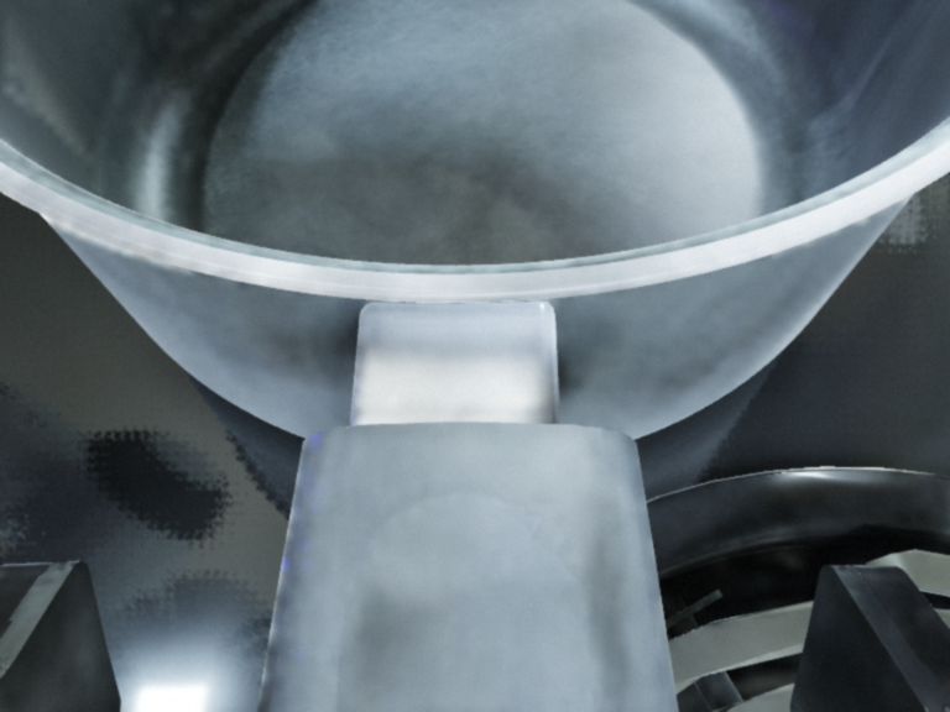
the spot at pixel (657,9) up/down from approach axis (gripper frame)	up 60 millimeters
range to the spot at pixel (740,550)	149 millimeters
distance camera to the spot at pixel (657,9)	219 millimeters
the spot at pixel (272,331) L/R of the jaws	left
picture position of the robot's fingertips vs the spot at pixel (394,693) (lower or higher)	higher
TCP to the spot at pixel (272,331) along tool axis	26 millimeters
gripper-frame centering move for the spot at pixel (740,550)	right 55 millimeters, down 39 millimeters
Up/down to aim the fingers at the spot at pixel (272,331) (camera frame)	up
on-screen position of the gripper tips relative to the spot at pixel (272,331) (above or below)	below
